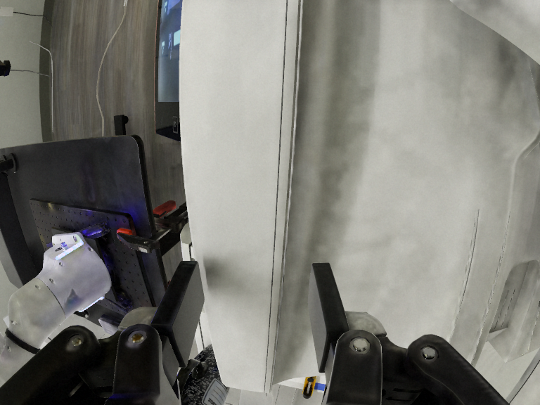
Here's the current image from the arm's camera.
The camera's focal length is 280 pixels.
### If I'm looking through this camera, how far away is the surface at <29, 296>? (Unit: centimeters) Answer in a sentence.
Judging by eye, the surface at <29, 296> is 35.8 centimeters from the camera.

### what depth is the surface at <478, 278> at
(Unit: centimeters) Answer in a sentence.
The surface at <478, 278> lies at roughly 13.0 centimeters from the camera.

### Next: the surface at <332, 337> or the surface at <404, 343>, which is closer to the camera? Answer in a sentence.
Of the surface at <332, 337> and the surface at <404, 343>, nearest the camera position is the surface at <332, 337>.

